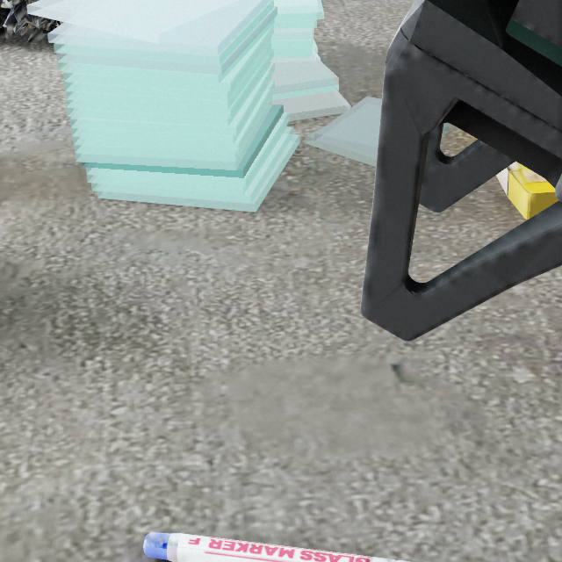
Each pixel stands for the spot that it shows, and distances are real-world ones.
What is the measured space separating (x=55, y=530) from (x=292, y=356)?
0.150 metres

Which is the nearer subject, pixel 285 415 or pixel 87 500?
pixel 87 500

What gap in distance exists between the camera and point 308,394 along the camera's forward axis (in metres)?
0.605

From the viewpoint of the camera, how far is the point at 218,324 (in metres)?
0.660

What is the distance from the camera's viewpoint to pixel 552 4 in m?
0.369

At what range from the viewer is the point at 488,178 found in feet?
1.291

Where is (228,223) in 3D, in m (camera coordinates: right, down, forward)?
(-0.028, -0.031, 0.753)

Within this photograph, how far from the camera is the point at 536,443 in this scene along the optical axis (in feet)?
1.867

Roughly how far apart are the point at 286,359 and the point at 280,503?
104mm

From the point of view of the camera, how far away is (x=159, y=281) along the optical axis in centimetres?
69.9

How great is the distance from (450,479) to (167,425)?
122mm

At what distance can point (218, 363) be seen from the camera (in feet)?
2.067

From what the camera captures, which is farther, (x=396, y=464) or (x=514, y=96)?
(x=396, y=464)

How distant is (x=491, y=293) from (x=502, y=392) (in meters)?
0.285

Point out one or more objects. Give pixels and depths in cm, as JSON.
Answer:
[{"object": "large glass square", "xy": [202, 61], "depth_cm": 71.7}, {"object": "glass plate", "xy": [279, 109], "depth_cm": 82.5}]

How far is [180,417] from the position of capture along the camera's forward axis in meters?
0.593

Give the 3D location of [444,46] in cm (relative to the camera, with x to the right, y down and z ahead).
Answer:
(3.3, -4.7, 28.3)

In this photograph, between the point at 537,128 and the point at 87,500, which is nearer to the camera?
the point at 537,128
